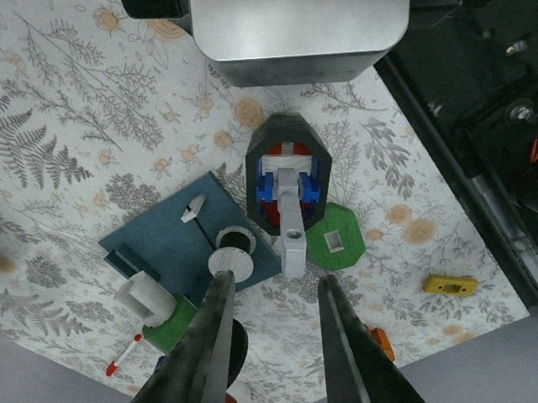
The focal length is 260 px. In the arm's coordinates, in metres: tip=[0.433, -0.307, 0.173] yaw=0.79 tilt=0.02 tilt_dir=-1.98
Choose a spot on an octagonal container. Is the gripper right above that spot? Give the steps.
Octagonal container: pixel (271, 134)
Spot straight below the gripper: (275, 188)
Gap right in the image ~ -0.005 m
Gap up in the image ~ 0.054 m
Image right, in the arm's axes = (cos(yaw), sin(yaw)) = (cos(0.79), sin(0.79)) = (0.704, 0.710)
Image up, in the arm's axes = (-sin(yaw), cos(yaw)) = (-0.710, 0.704)
Move = gap right * image right + gap up * image up = -0.005 * (0.704, 0.710) + 0.054 * (-0.710, 0.704) = (-0.042, 0.034) m
Target = tip + move = (0.433, -0.307) + (-0.042, 0.034) = (0.391, -0.273) m
Distance to move = sqrt((-0.042)**2 + 0.034**2) = 0.054 m
Lined up (within 0.02 m)? 0.054 >= 0.02, so no
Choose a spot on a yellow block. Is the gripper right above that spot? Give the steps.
Yellow block: pixel (461, 287)
Spot straight below the gripper: (275, 188)
Gap right in the image ~ 0.260 m
Gap up in the image ~ -0.172 m
Image right, in the arm's axes = (cos(yaw), sin(yaw)) = (cos(0.79), sin(0.79)) = (0.704, 0.710)
Image up, in the arm's axes = (-sin(yaw), cos(yaw)) = (-0.710, 0.704)
Move = gap right * image right + gap up * image up = 0.260 * (0.704, 0.710) + (-0.172) * (-0.710, 0.704) = (0.305, 0.064) m
Target = tip + move = (0.433, -0.307) + (0.305, 0.064) = (0.738, -0.243) m
Distance to move = sqrt(0.305**2 + 0.064**2) = 0.312 m
Lined up (within 0.02 m)? 0.312 >= 0.02, so no
